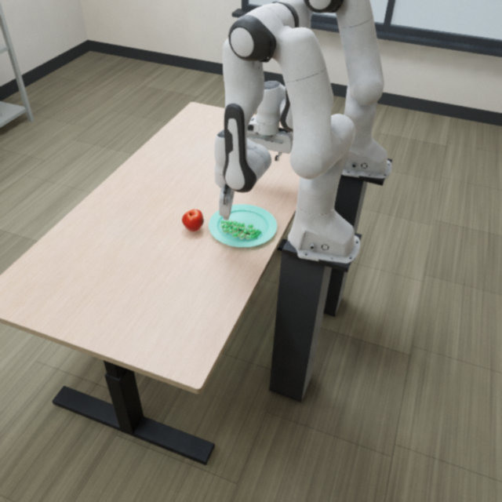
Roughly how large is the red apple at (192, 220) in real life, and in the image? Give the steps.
Physical span ≈ 7.8 cm
Endpoints: (192, 209), (192, 231)
Span in the image = 231 − 209 = 22 px
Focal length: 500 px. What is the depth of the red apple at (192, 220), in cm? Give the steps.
Distance from the camera = focal length × physical span / span in the image = 500 × 7.8 / 22 = 177.3 cm
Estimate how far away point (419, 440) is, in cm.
190.9
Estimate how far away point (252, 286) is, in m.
1.56
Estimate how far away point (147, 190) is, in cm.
192.7
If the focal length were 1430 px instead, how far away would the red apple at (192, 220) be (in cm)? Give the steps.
Distance from the camera = focal length × physical span / span in the image = 1430 × 7.8 / 22 = 507.0 cm
